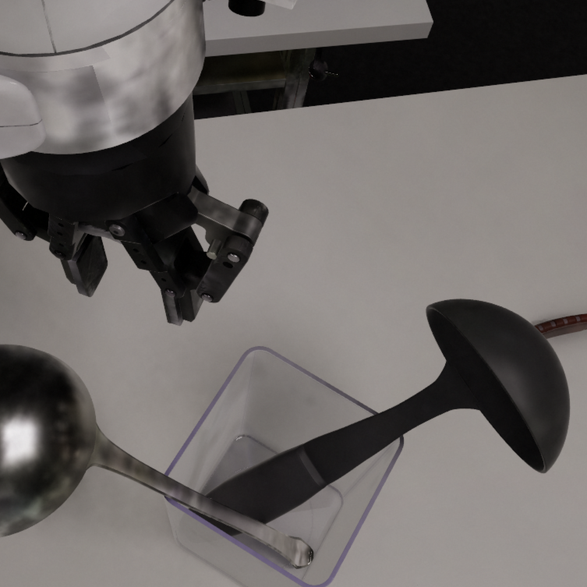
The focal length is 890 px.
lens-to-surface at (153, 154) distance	31 cm
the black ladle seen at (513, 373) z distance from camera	40 cm
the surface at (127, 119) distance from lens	28 cm
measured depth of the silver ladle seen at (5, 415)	38 cm
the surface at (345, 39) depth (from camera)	84 cm
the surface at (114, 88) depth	26 cm
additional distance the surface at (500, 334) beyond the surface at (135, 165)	10 cm
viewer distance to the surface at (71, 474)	40 cm
